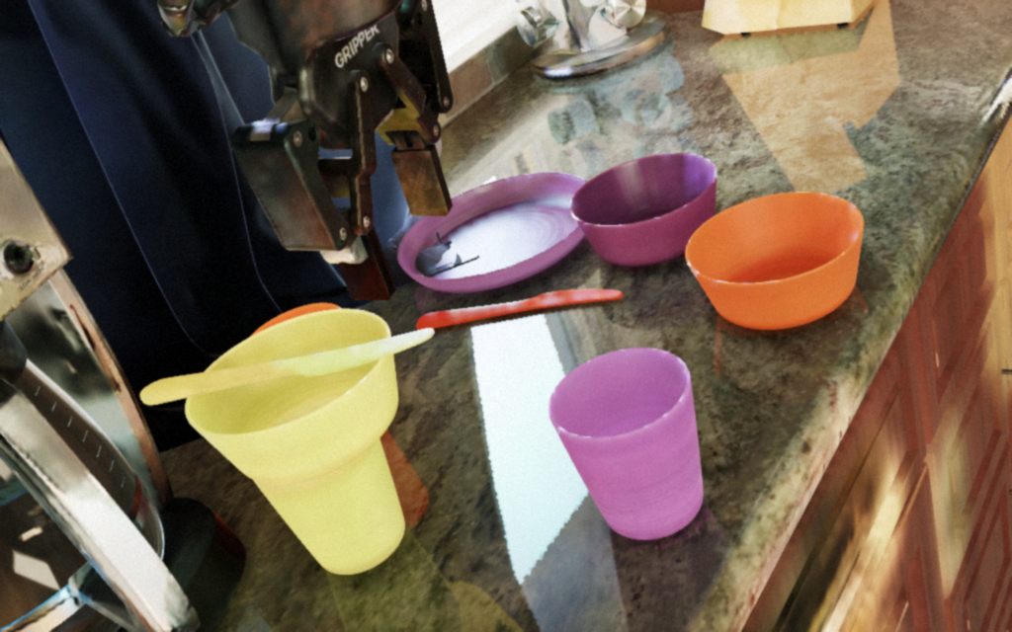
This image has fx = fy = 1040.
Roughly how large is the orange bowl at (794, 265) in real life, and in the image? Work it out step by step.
Real size ≈ 10.5 cm
Edge pixels: (698, 281), (861, 240)
Size in the image = √((861 - 698)² + (281 - 240)²) = 168 px
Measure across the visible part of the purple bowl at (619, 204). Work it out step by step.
Real size ≈ 10.6 cm
Edge pixels: (580, 228), (715, 194)
Size in the image = √((715 - 580)² + (228 - 194)²) = 139 px
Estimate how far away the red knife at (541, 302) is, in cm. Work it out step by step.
Real size ≈ 16.7 cm
Edge pixels: (417, 322), (618, 290)
Size in the image = √((618 - 417)² + (322 - 290)²) = 204 px
Distance from the camera = focal length · real size / size in the image = 1040 · 16.7 / 204 = 85.1 cm
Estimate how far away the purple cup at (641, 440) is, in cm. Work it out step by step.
Real size ≈ 10.3 cm
Edge pixels: (599, 355), (685, 526)
Size in the image = √((685 - 599)² + (526 - 355)²) = 191 px
Distance from the camera = focal length · real size / size in the image = 1040 · 10.3 / 191 = 56.1 cm
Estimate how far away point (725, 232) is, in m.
0.752
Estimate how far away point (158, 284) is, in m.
0.846
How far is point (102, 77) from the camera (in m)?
0.836
